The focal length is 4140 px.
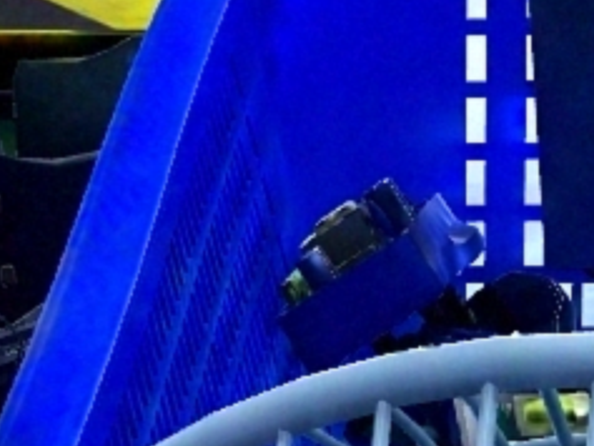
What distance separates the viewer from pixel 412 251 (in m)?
1.105

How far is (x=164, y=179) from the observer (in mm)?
1030

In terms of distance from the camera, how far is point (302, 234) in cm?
118.5

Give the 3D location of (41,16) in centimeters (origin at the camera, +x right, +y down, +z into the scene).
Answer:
(-9.2, -7.4, 149.1)

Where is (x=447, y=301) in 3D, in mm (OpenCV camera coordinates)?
(42, 22, 1148)

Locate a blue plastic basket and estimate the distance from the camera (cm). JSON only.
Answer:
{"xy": [204, 126], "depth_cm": 108.6}

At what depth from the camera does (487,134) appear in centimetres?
119.3

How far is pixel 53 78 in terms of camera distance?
1403mm

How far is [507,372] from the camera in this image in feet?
2.032

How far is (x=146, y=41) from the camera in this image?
112.3cm

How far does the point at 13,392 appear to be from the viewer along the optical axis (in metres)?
0.922
